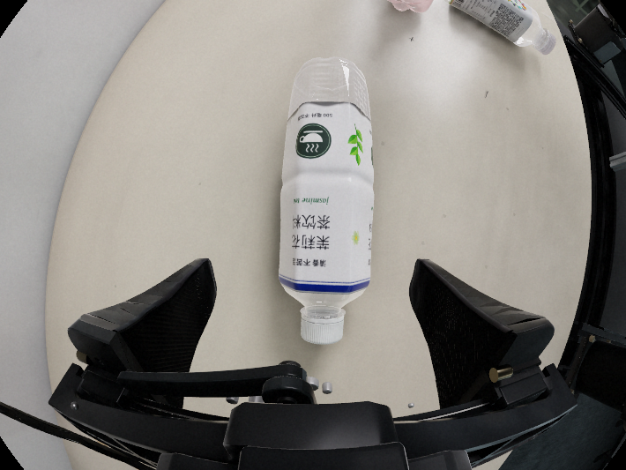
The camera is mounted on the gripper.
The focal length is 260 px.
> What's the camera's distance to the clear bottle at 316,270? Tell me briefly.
It's roughly 15.1 cm from the lens.
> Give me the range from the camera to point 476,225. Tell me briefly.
Somewhere near 20.6 cm.
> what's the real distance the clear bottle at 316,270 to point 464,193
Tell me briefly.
Close to 16.2 cm.
